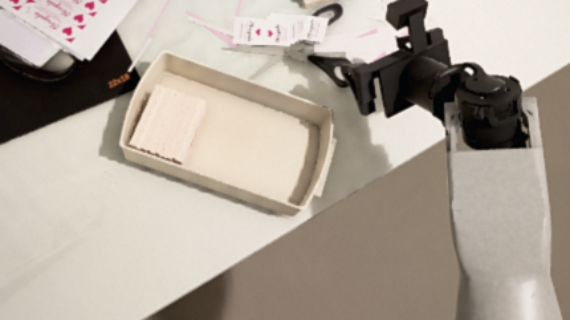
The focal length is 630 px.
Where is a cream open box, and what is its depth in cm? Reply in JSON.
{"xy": [292, 146], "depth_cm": 87.0}
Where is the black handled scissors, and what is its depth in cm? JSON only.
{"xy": [326, 64], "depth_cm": 92.8}
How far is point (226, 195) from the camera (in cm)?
83.4
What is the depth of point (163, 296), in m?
0.769
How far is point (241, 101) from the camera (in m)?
0.884
